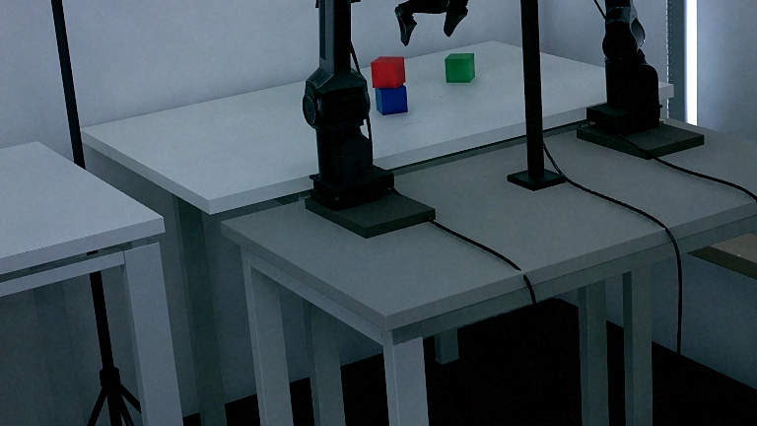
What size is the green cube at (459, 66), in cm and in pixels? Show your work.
Actual size ≈ 6.2 cm
Edges: (459, 53), (459, 82)
Size in the image = 82 - 53 = 29 px
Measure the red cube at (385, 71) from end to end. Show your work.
Actual size ≈ 6.6 cm
Edges: (371, 71), (405, 71)
Size in the image = 405 - 371 = 34 px
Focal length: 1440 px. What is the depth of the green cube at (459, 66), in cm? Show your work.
Depth = focal length * actual size / size in the image = 1440 * 6.2 / 29 = 307.9 cm
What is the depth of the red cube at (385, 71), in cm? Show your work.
Depth = focal length * actual size / size in the image = 1440 * 6.6 / 34 = 279.5 cm
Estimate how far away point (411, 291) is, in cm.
200.1
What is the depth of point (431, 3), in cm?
269.4
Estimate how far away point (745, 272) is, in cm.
294.5
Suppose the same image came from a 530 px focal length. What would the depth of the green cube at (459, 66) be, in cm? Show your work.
Depth = focal length * actual size / size in the image = 530 * 6.2 / 29 = 113.3 cm
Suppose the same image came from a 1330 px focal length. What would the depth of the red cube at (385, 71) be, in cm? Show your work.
Depth = focal length * actual size / size in the image = 1330 * 6.6 / 34 = 258.2 cm
